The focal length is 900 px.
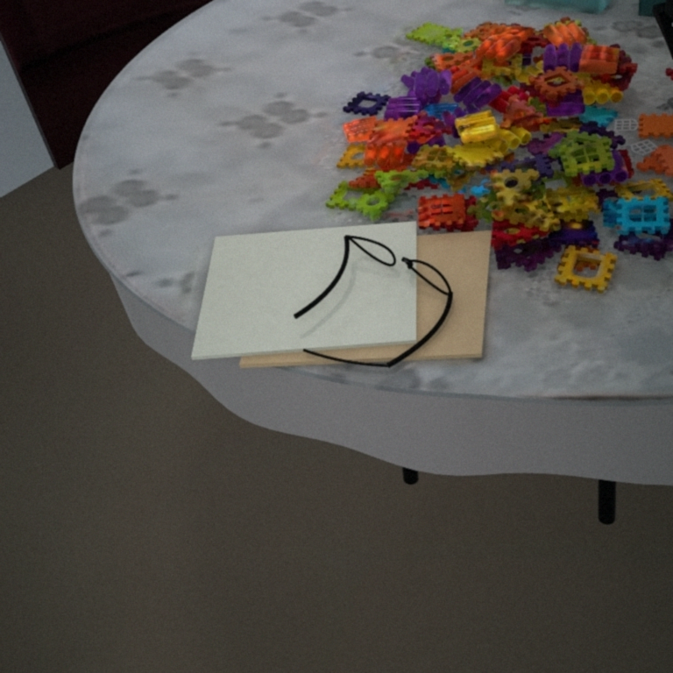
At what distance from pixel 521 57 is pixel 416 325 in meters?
0.489

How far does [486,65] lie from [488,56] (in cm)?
1.2

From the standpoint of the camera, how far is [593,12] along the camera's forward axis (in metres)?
1.245

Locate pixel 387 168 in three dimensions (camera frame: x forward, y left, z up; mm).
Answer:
(1016, -58, 190)

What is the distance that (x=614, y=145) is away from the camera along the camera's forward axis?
3.112 feet

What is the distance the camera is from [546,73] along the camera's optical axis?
1.030m

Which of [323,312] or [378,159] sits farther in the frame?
[378,159]

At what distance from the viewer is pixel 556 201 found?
90.9 centimetres

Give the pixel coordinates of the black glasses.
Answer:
(420,343)

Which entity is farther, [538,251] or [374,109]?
[374,109]

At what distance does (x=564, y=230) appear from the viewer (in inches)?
34.82

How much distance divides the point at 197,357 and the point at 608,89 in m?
0.572

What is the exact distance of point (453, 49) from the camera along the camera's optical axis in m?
1.213

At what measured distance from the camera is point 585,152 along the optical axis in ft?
2.981

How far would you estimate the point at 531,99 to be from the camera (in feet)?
3.396

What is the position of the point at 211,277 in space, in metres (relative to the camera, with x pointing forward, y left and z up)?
(0.925, 0.129, 0.061)

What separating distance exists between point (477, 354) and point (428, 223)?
0.612 ft

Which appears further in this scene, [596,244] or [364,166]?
[364,166]
